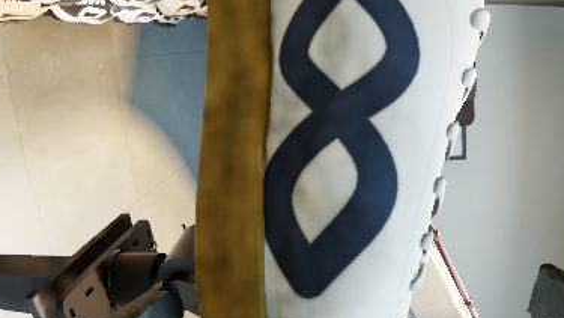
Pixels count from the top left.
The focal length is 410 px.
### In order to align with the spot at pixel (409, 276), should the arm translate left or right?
Right.

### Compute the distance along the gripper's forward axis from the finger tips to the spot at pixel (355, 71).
1.4 inches.

